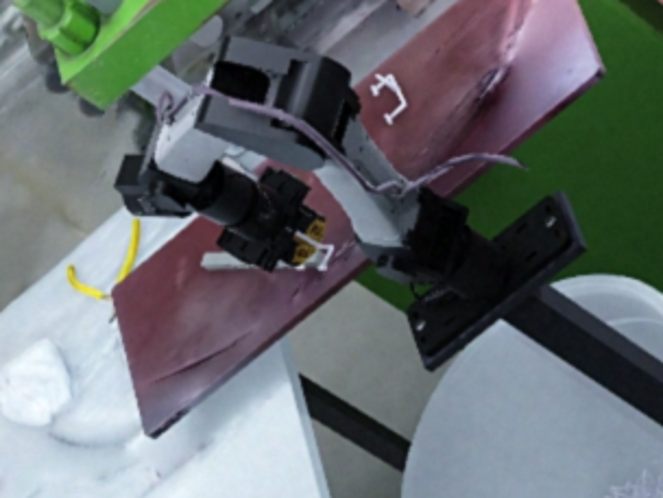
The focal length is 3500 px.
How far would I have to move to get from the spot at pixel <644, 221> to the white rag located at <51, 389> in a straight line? 0.72 metres
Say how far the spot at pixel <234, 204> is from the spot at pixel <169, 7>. 0.31 metres
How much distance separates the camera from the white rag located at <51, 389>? 4.01 metres
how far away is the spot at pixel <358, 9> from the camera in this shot 3.84 metres
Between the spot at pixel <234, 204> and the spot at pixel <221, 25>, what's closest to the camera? the spot at pixel <234, 204>
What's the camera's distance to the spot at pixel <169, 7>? 3.69 metres
